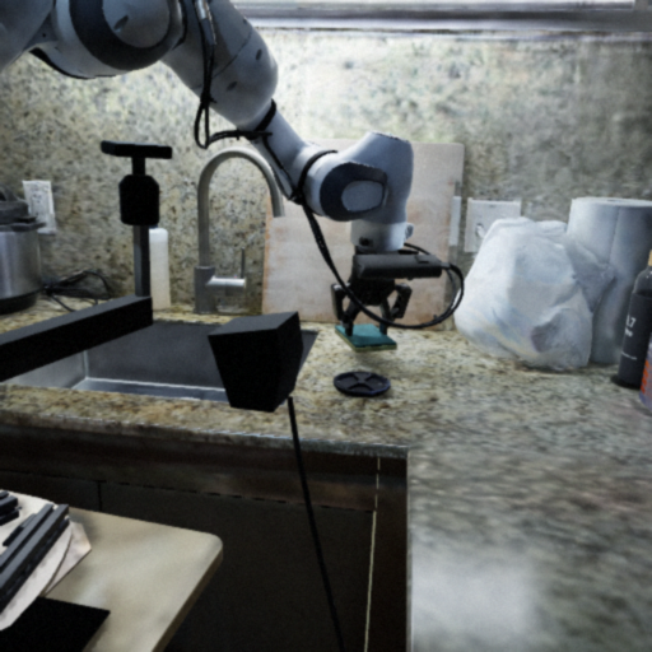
Input: Checking: how far is the green sponge at [366, 334] from my camera right now?
Output: 110.3 cm.
Input: Compared with the tap lever handle at [240, 283], is point [240, 534] farther from the camera?
Output: No.
Input: Where along the depth axis is the white plastic bag at [512, 284], counting from the camera?
Output: 107.2 cm.
Input: Estimate depth: the tap faucet at [209, 284].
Output: 134.6 cm.
Input: Please identify which of the black sink stopper at [352, 385] and point [50, 586] is nearest the camera.
Output: Point [50, 586].
Input: Pick the nearer of point [601, 618] and point [433, 224].
Output: Point [601, 618].
Input: Need depth of point [404, 334] from the camera.
Output: 127.5 cm.
